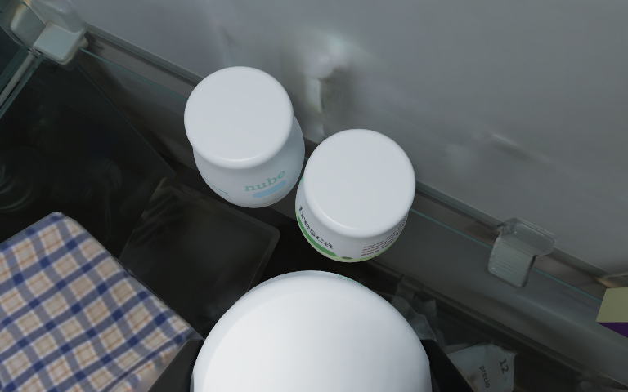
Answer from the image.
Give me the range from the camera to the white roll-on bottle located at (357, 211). About 20.1 cm.
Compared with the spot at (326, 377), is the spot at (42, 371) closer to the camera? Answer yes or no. No.
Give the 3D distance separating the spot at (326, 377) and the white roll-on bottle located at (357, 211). About 11.3 cm.
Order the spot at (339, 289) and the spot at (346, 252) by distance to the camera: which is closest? The spot at (339, 289).
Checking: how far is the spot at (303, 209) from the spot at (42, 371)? About 16.1 cm.
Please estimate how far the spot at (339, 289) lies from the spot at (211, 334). About 2.5 cm.
